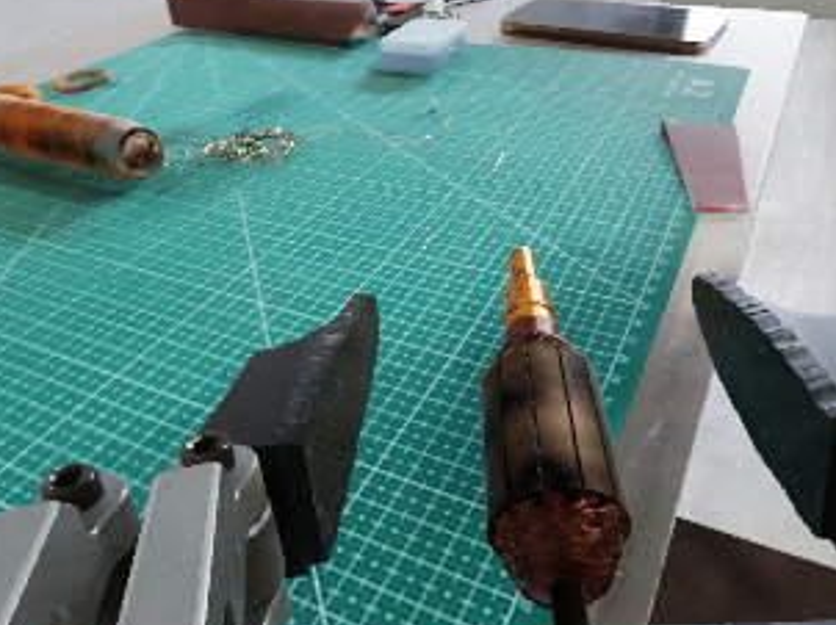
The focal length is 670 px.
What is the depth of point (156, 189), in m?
0.331
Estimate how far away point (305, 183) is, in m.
0.328
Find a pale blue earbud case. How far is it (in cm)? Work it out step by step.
Location: (430, 53)
Edges: (379, 45), (464, 45)
Apparent span = 464 - 379 = 85 px
Physical span: about 6.1 cm
Distance from the camera = focal length * physical span / apparent span = 670 * 6.1 / 85 = 48.1 cm
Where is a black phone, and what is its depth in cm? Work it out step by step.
Location: (643, 31)
Edges: (501, 16), (721, 35)
Apparent span = sqrt((721 - 501)^2 + (35 - 16)^2) = 221 px
Physical span: about 16.3 cm
Distance from the camera = focal length * physical span / apparent span = 670 * 16.3 / 221 = 49.4 cm
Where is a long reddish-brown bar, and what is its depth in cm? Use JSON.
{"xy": [358, 17], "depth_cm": 49.3}
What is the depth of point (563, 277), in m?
0.254
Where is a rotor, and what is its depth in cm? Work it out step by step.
Location: (535, 391)
Edges: (482, 441), (611, 436)
Apparent span = sqrt((611 - 482)^2 + (441 - 436)^2) = 129 px
Physical span: about 3.1 cm
Distance from the camera = focal length * physical span / apparent span = 670 * 3.1 / 129 = 16.1 cm
